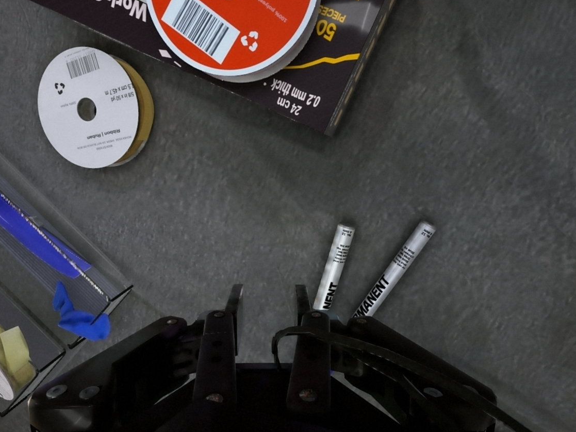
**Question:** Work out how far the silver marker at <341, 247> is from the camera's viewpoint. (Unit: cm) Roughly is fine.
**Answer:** 28 cm

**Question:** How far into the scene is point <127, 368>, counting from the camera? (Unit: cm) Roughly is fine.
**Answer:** 12 cm

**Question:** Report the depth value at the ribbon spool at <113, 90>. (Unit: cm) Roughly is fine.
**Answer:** 28 cm

